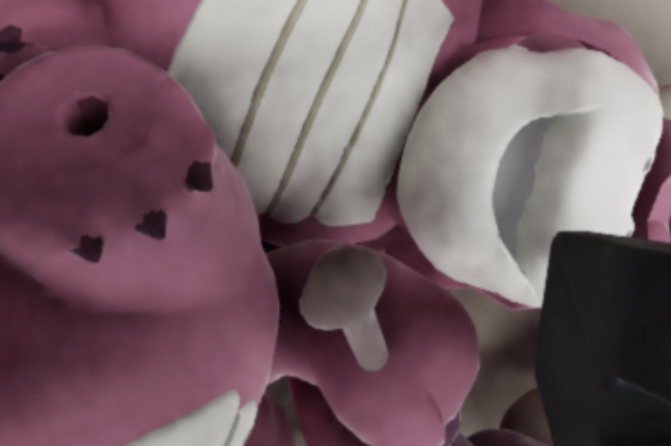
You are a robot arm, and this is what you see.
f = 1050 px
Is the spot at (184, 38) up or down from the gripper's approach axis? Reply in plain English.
In the tool frame, the vertical direction toward the spot at (184, 38) is up.

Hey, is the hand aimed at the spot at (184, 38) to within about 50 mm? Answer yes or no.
Yes

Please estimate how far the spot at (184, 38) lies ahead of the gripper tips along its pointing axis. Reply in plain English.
Along the gripper's pointing direction, the spot at (184, 38) lies ahead of the fingertips by 7 mm.

